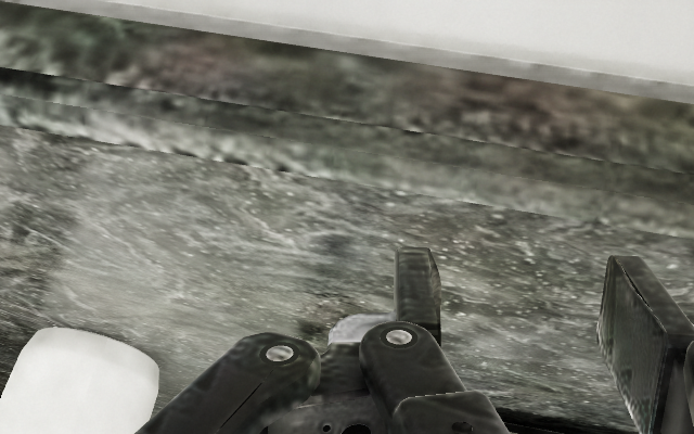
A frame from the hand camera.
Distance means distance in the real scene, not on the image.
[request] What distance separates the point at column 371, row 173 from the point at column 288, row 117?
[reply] 28 millimetres
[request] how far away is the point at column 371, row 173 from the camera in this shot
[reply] 218 millimetres
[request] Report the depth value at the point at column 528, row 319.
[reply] 280 millimetres
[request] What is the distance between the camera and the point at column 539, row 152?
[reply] 212 millimetres
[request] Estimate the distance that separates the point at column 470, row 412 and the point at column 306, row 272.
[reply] 191 millimetres
